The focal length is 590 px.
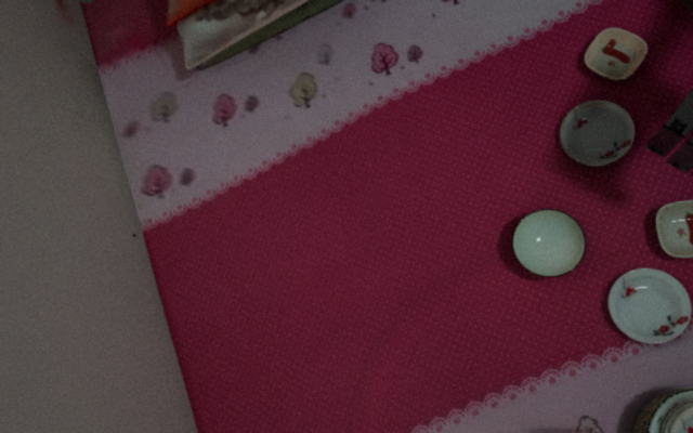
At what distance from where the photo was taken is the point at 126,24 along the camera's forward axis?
1641mm

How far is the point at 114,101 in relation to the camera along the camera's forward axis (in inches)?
62.32

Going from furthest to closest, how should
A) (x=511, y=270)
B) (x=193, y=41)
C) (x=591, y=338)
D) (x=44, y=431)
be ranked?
(x=193, y=41) > (x=511, y=270) > (x=591, y=338) > (x=44, y=431)

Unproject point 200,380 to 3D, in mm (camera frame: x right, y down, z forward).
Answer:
(-329, 371, 1330)

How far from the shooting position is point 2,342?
2.994ft

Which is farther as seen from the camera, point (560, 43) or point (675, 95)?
point (560, 43)

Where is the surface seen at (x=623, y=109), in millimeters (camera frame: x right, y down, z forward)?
(545, -210, 1158)

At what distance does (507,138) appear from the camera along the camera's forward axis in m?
1.243

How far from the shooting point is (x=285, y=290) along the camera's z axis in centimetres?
131.4

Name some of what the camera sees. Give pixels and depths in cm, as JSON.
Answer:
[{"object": "flowered plate", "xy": [585, 138], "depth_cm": 119.0}, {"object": "square dish", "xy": [619, 43], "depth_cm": 120.5}]

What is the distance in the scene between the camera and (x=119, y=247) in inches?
52.02

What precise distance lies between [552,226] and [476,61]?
1.351 ft

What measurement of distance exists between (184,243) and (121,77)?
0.530 meters

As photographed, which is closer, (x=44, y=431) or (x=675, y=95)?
(x=44, y=431)

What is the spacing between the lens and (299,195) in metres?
1.362

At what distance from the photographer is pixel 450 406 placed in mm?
1151

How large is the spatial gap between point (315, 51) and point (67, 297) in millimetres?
793

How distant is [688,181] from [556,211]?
25.7 cm
